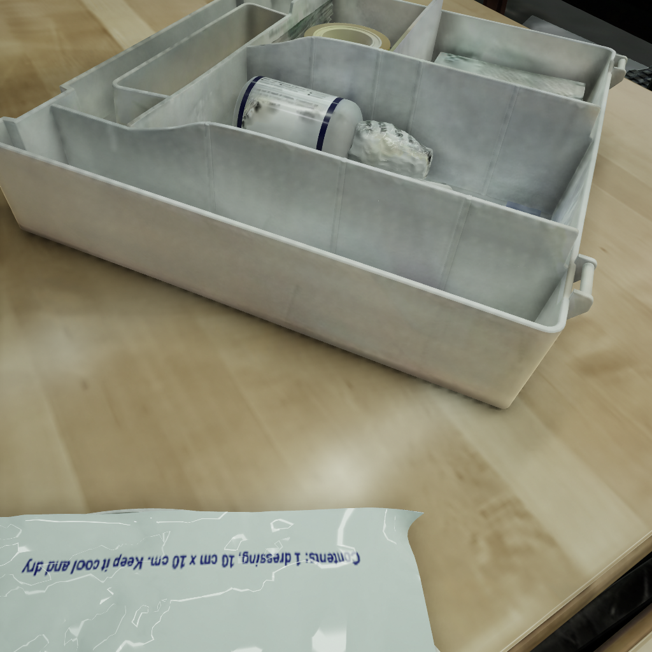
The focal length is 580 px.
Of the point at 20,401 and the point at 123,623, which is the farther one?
the point at 20,401

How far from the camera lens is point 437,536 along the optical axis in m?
0.157

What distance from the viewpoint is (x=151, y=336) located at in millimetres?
197

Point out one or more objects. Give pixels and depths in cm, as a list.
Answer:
- white compartment tray (277, 230): 21.2 cm

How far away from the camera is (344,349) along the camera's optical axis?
19.8cm

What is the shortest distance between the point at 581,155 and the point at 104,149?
7.51 inches

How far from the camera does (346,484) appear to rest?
0.165 meters

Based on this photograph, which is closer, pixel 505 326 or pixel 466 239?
pixel 505 326

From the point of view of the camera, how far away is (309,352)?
0.649ft

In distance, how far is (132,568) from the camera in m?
0.116

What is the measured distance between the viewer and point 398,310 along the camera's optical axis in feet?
0.570

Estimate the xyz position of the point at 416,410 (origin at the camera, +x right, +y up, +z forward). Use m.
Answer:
(0.029, -0.027, 0.185)

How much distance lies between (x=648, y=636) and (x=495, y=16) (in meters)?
0.440

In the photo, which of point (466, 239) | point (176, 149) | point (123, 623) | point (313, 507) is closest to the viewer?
point (123, 623)

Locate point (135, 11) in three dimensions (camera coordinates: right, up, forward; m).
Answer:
(-0.128, 0.212, 0.393)

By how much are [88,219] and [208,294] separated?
1.94 inches

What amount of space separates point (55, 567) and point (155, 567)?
0.066 ft

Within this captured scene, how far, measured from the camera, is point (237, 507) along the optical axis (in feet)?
0.517
